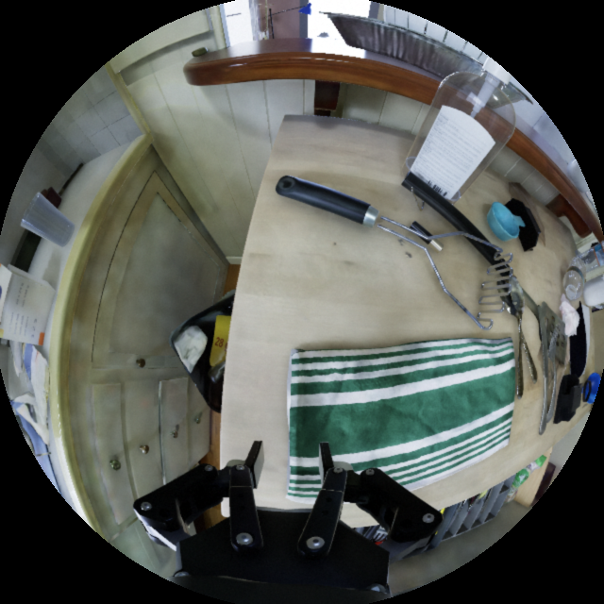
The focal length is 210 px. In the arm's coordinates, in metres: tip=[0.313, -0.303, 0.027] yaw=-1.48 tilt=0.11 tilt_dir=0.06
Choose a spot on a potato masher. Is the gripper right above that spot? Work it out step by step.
Potato masher: pixel (341, 201)
Going straight down, the gripper lands at: (293, 434)
Gap right in the picture ≈ 0.051 m
Gap up in the picture ≈ 0.238 m
Picture right, in the arm's axes = (cos(yaw), sin(yaw)) = (cos(-1.48), sin(-1.48)) = (0.091, -0.996)
Picture up, in the arm's axes = (-sin(yaw), cos(yaw)) = (0.996, 0.091)
Move = gap right × picture right + gap up × picture up = 0.051 × (0.091, -0.996) + 0.238 × (0.996, 0.091) = (0.242, -0.029) m
New position = tip + move = (0.313, -0.303) + (0.242, -0.029) = (0.555, -0.332) m
Length of the move = √(0.242² + (-0.029)²) = 0.244 m
Lined up (within 0.02 m)? 0.244 ≥ 0.02, so no
